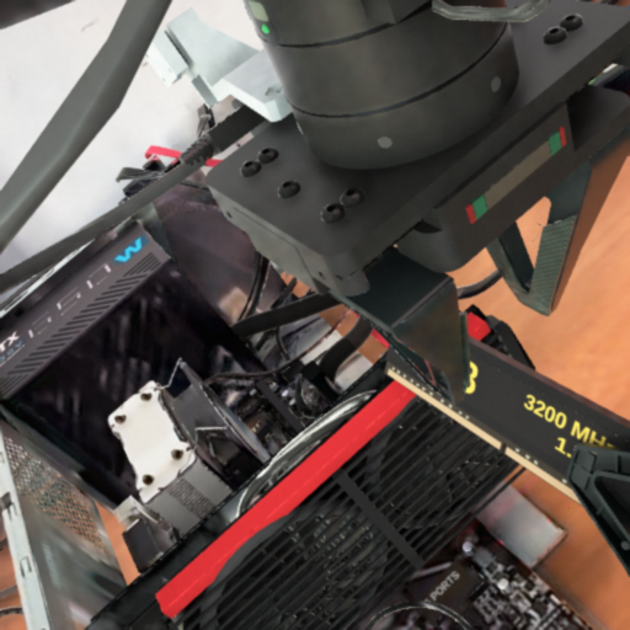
### Distance from camera: which is greater, the spot at pixel column 540, row 427 or the spot at pixel column 21, row 417? Tell me briefly.
The spot at pixel column 21, row 417 is more distant.

### Is the spot at pixel column 15, row 556 located more distant from the camera compared to the spot at pixel column 428, row 62?
Yes

### How far into the scene is the spot at pixel column 459, row 73, counting from the camera in m? Tell me briefly.
About 0.166m.

### I'd like the distance from the camera to the spot at pixel column 311, row 64. (in m) Tell me briefly.
0.165m or so.

### Range to the spot at pixel column 592, row 148 in m? Tell me briefly.
Its depth is about 0.194m.

### The spot at pixel column 21, row 417 from the spot at pixel column 459, row 73, distance in m? Tell me briefly.
Just about 0.456m.

